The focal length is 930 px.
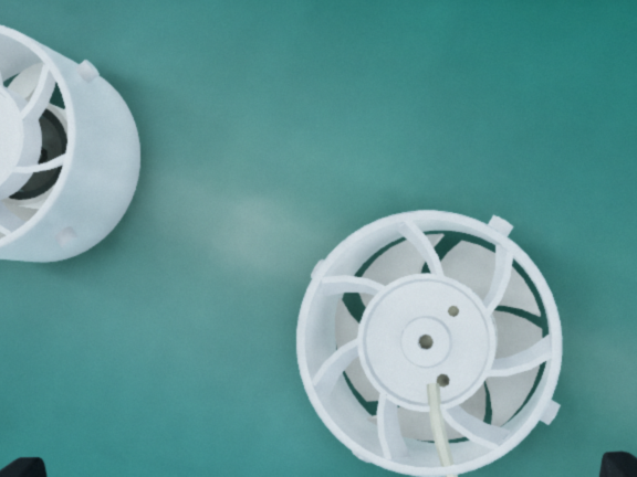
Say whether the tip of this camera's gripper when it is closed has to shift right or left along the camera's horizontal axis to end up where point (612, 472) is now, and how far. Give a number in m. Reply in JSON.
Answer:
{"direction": "right", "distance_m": 0.033}

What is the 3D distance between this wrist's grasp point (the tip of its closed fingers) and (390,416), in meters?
0.065

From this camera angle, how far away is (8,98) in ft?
0.643

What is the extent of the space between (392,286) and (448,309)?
0.011m

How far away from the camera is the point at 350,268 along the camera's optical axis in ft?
0.661

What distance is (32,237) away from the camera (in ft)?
0.646

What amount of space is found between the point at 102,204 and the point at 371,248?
0.204 feet

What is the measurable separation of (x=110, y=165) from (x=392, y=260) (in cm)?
6.7

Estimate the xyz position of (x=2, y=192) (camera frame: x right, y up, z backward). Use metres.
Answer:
(-0.067, 0.010, -0.199)

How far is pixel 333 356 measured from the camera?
0.178 meters

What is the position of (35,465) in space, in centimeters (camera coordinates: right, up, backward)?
(-3.3, -2.7, -10.9)

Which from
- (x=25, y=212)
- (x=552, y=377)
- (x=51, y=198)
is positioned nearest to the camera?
(x=552, y=377)

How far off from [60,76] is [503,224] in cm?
9.6

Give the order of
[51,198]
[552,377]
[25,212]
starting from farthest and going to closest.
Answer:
[25,212] > [51,198] > [552,377]

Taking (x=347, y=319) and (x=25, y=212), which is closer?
(x=347, y=319)

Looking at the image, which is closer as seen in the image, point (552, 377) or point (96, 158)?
point (552, 377)

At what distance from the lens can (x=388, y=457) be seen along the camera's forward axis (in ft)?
0.571

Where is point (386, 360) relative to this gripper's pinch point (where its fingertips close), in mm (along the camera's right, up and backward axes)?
(12, 8, -62)

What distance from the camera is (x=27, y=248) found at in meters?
0.202

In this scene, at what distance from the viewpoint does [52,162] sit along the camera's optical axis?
0.193m

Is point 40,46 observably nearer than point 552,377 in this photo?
No

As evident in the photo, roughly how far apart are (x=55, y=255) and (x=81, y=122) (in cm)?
3.9

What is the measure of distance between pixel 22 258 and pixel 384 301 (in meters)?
0.088

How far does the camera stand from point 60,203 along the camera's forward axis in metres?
0.194

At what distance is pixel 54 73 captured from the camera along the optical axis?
0.635 ft

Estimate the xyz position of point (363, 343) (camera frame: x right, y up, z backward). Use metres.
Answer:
(0.009, -0.020, -0.177)
